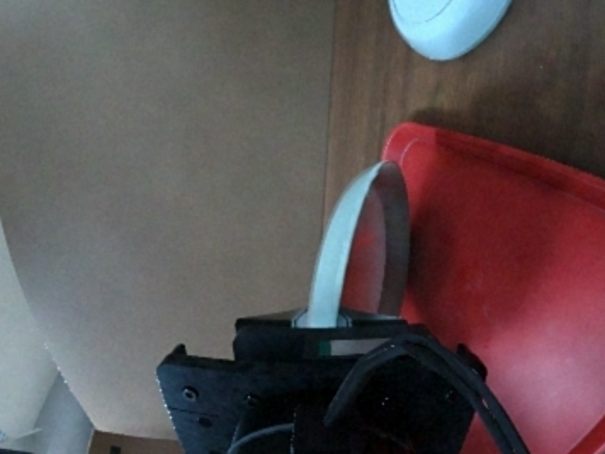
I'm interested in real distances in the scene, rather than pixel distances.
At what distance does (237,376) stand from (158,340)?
739 millimetres

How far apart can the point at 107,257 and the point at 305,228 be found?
1.436 feet

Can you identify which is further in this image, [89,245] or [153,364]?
[153,364]

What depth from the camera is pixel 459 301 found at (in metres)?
0.216

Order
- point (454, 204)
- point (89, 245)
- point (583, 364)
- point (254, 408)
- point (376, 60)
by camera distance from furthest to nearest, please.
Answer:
point (89, 245), point (376, 60), point (454, 204), point (583, 364), point (254, 408)

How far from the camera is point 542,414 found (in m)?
0.123

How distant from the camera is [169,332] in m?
0.684

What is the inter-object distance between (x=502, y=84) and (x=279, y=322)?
0.633ft

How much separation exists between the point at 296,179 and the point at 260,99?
0.166 m

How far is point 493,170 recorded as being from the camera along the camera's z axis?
0.175m

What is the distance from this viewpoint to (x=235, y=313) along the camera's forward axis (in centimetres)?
68.9

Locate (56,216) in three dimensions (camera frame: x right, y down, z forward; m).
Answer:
(-0.537, -0.016, 0.535)

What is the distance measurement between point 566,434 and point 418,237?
0.210m

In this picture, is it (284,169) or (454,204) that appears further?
(284,169)

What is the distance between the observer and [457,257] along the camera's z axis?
0.718 feet

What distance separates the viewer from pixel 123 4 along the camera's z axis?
0.407 metres

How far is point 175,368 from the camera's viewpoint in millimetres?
82

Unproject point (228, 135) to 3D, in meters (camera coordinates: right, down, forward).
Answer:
(-0.136, -0.166, 0.541)

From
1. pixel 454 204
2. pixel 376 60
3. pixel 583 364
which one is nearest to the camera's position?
pixel 583 364

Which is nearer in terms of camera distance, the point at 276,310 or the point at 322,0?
the point at 322,0

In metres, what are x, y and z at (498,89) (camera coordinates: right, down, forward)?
(0.128, -0.090, 0.162)

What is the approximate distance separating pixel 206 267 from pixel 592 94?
657 mm

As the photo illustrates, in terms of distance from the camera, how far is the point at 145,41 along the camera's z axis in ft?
1.464
